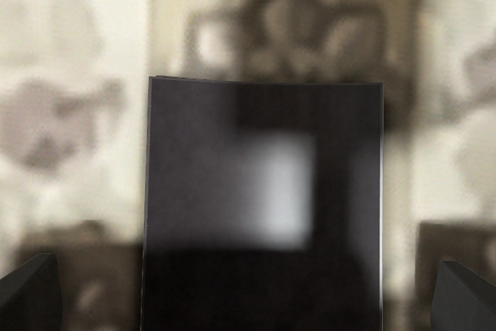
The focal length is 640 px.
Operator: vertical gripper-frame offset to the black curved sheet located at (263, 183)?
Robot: 5 mm up in the tool frame.
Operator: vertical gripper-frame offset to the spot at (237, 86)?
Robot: 23 mm up in the tool frame.
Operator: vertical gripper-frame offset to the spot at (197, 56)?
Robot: 28 mm up in the tool frame.
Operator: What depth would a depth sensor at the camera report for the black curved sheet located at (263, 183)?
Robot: About 136 mm.
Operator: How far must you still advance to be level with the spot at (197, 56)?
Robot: I'd say 40 mm.
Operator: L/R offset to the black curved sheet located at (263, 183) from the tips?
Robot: Roughly 4 mm to the right.
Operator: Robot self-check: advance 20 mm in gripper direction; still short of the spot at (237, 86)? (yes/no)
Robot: yes
